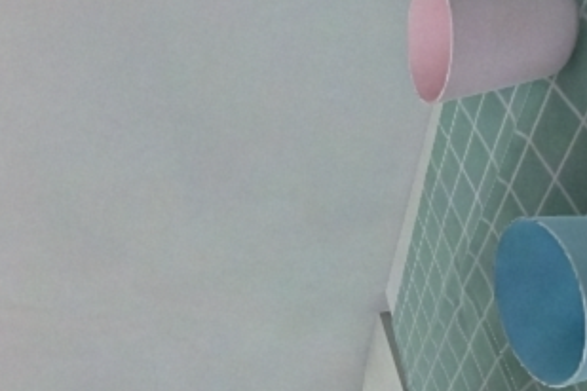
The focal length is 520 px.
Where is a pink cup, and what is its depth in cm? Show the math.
Pixel: (485, 38)
Edges: (407, 37), (577, 37)
Span in pixels = 577 - 407 = 170 px
True span ≈ 10.3 cm
Distance = focal length × true span / span in pixels = 520 × 10.3 / 170 = 31.5 cm
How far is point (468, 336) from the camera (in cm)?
52.5
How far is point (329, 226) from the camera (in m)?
0.69
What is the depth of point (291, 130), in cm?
54.3
